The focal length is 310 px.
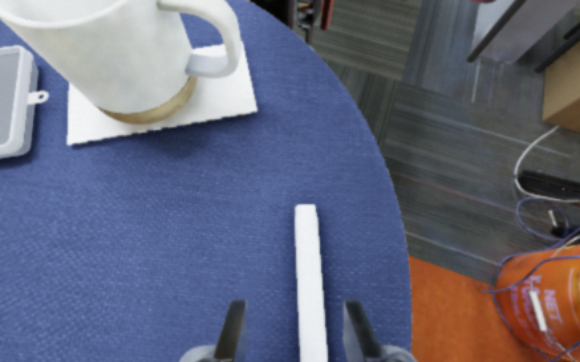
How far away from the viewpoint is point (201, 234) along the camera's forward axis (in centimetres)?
23.3

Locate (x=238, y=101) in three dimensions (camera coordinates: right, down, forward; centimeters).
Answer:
(-4.5, -6.9, 26.0)

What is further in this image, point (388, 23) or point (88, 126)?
point (388, 23)

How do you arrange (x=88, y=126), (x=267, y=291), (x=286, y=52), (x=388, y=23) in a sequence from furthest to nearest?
(x=388, y=23), (x=286, y=52), (x=88, y=126), (x=267, y=291)

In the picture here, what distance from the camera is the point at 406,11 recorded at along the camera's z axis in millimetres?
1255

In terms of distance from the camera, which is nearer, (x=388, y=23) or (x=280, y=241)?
(x=280, y=241)

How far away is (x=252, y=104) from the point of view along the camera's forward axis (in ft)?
0.85

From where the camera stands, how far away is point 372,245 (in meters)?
0.23

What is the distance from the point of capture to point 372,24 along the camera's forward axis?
1.23 m

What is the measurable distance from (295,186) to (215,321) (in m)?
0.11

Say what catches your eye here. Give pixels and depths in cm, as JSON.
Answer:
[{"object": "white marker", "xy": [311, 245], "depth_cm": 21.6}, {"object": "white mug", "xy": [128, 48], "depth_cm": 16.6}]

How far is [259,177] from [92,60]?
13.3 centimetres

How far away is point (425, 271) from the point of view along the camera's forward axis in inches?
37.27

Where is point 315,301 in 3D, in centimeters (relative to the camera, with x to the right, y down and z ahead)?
(1.5, 7.7, 20.5)

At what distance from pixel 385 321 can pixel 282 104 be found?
18.5 centimetres

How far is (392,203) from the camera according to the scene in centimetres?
24.4

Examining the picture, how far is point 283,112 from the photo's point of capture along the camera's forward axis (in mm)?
265

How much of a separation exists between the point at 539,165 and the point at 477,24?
23.70 inches
